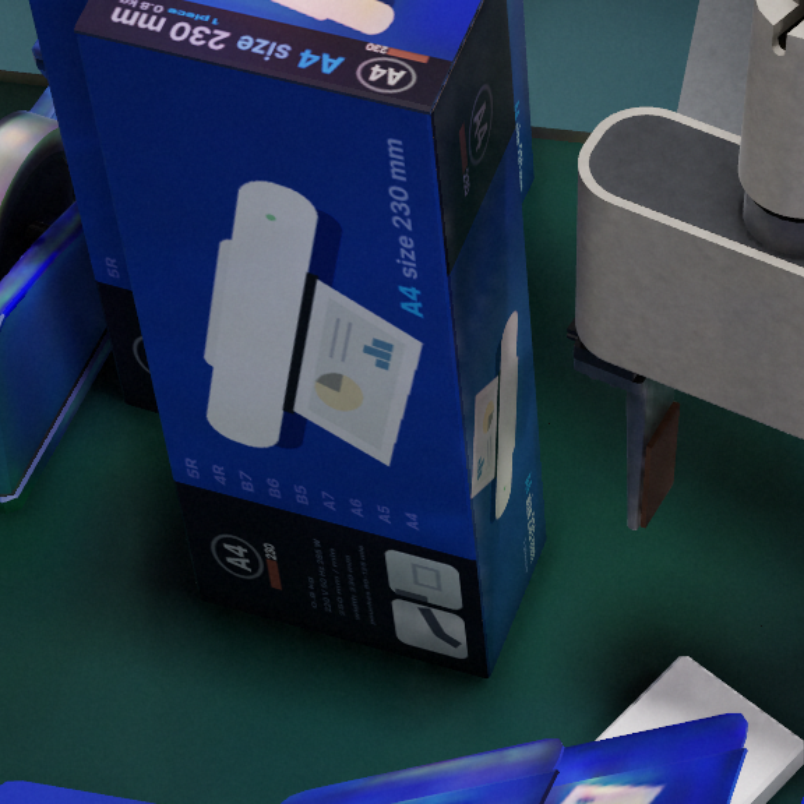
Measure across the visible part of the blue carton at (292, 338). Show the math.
Physical size ~ 14.3 cm
Edge pixels: (145, 349), (530, 321)
Apparent size = sqrt((530 - 145)**2 + (349 - 321)**2) = 386 px
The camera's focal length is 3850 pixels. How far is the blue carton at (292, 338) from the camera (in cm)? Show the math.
Depth = focal length * physical size / apparent size = 3850 * 14.3 / 386 = 142.6 cm
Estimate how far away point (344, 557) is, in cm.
150.4
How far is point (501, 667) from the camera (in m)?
1.547
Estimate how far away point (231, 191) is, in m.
1.324
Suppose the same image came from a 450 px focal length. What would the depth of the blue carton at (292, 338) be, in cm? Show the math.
Depth = focal length * physical size / apparent size = 450 * 14.3 / 386 = 16.7 cm
